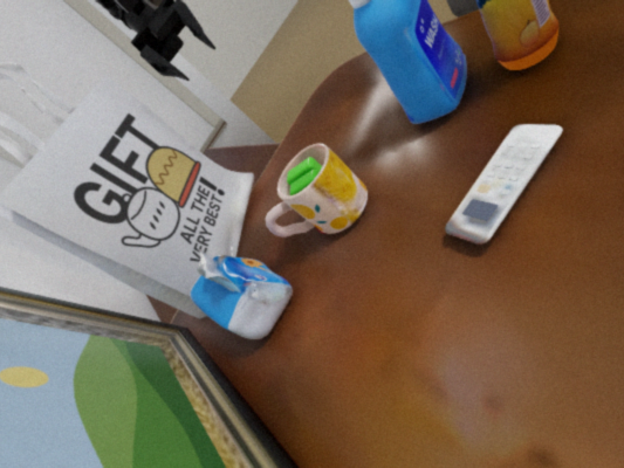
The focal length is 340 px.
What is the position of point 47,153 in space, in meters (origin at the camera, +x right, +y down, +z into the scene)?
(-0.382, -0.115, 0.482)

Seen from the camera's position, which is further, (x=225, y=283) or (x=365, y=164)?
(x=365, y=164)

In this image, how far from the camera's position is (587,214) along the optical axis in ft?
0.980

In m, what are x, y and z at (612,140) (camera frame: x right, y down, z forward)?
(0.271, -0.084, 0.317)

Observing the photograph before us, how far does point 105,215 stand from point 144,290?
0.143 meters

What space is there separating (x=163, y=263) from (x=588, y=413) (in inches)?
21.31

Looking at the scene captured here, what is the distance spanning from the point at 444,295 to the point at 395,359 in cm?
8.1

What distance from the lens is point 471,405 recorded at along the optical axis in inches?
11.08

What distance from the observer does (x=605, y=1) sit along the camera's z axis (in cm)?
40.2

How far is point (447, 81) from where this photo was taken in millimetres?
450

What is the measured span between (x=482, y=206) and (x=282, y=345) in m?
0.298

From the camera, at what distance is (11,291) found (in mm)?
470

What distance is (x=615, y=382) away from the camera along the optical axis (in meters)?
0.234

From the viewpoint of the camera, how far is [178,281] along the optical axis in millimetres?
565

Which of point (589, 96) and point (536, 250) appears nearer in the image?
point (536, 250)

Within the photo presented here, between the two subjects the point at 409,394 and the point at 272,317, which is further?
the point at 272,317

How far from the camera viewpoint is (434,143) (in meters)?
0.468
